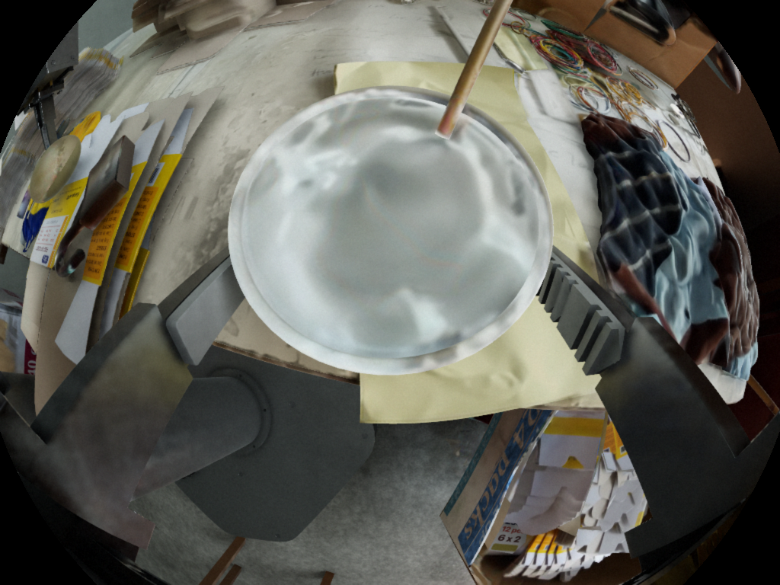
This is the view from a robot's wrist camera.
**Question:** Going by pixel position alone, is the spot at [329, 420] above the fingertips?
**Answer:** nope

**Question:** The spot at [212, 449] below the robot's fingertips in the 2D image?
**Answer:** yep

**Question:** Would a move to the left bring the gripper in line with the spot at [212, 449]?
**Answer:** yep

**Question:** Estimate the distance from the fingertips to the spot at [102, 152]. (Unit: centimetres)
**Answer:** 24.4 centimetres

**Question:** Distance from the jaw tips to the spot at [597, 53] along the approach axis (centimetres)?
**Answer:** 17.8 centimetres

